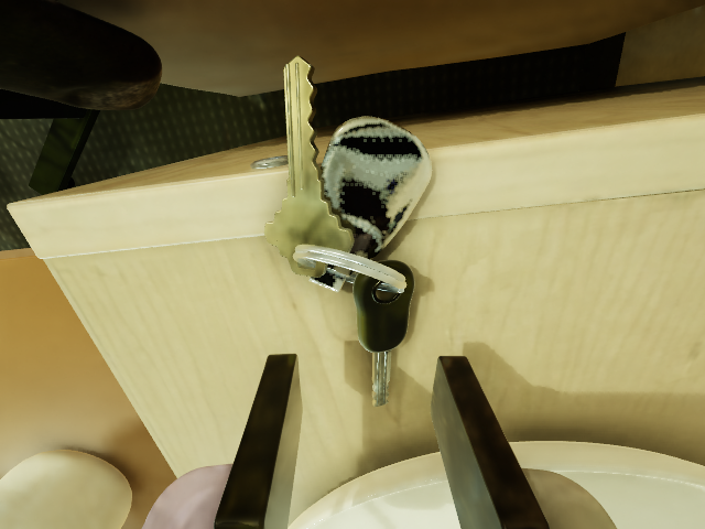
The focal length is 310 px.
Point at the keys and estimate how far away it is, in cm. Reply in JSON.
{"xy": [386, 191], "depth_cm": 7.9}
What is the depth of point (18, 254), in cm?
15.6
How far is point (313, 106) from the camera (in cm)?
7.3
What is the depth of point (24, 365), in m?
0.181
